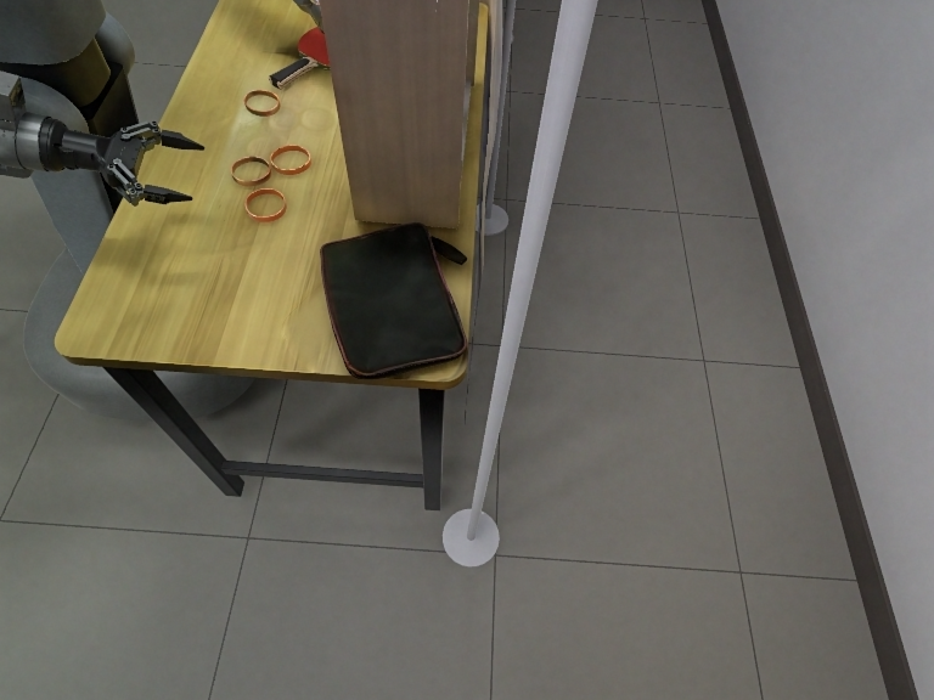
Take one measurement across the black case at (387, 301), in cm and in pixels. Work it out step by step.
Actual size ≈ 18.4 cm
Opposite edges: (329, 316), (447, 287)
Size in the image = √((447 - 329)² + (316 - 287)²) = 122 px
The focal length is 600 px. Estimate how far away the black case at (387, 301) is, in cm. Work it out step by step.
Distance = focal length × actual size / size in the image = 600 × 18.4 / 122 = 90.5 cm
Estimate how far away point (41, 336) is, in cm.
141.5
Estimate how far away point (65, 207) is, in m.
1.12
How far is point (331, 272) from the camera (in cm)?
91.7
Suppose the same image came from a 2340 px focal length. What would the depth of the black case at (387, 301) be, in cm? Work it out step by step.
Distance = focal length × actual size / size in the image = 2340 × 18.4 / 122 = 352.9 cm
